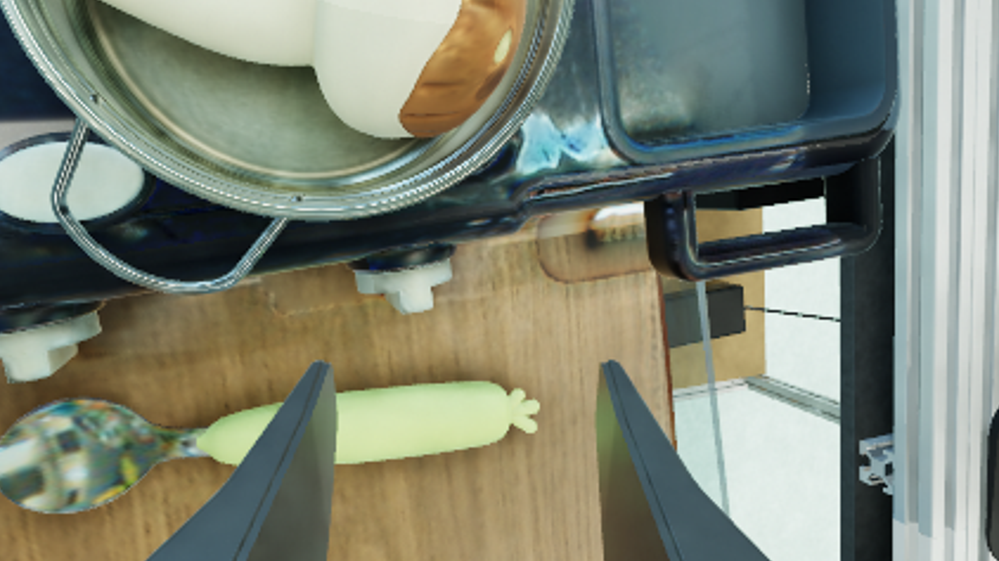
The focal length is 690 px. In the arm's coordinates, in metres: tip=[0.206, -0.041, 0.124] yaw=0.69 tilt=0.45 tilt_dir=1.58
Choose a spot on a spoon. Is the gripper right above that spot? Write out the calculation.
Spoon: pixel (50, 441)
Where the gripper would land: (368, 296)
Gap right in the picture ~ -0.088 m
Gap up in the picture ~ -0.035 m
Picture right, in the arm's axes = (cos(yaw), sin(yaw)) = (cos(0.69), sin(0.69)) = (0.771, 0.637)
Picture up, in the arm's axes = (-sin(yaw), cos(yaw)) = (-0.637, 0.771)
Move = gap right * picture right + gap up * picture up = -0.088 * (0.771, 0.637) + (-0.035) * (-0.637, 0.771) = (-0.046, -0.083) m
Goal = tip + move = (0.206, -0.041) + (-0.046, -0.083) = (0.160, -0.124) m
Distance to move = sqrt((-0.046)**2 + (-0.083)**2) = 0.095 m
Lined up (within 0.02 m)? 0.095 >= 0.02, so no
